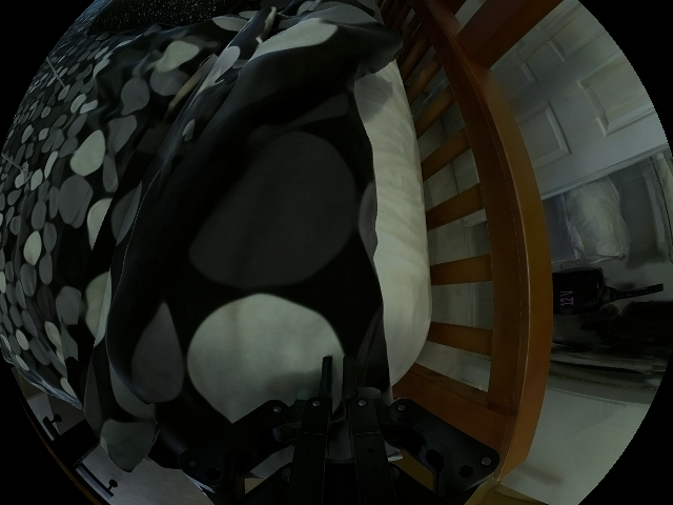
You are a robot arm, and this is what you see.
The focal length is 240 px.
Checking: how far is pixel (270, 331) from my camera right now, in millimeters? roughly 145 mm
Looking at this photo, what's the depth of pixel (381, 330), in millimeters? roughly 174 mm
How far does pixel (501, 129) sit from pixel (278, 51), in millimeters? roughly 260 mm
